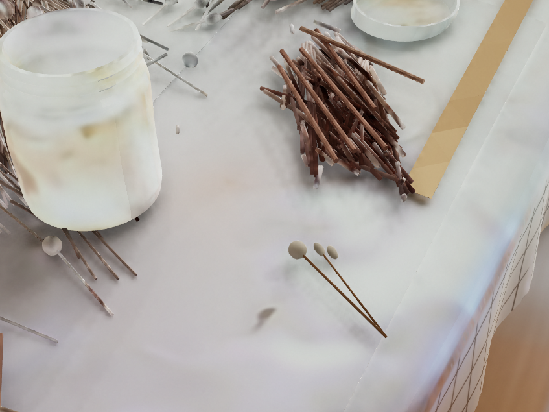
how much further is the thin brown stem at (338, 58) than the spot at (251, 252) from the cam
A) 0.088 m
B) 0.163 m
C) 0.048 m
A
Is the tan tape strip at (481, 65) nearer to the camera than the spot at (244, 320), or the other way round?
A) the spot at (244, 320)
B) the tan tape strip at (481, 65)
A
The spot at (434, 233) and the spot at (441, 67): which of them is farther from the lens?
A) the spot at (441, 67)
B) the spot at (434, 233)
A
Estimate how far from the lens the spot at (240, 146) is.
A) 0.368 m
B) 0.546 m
B
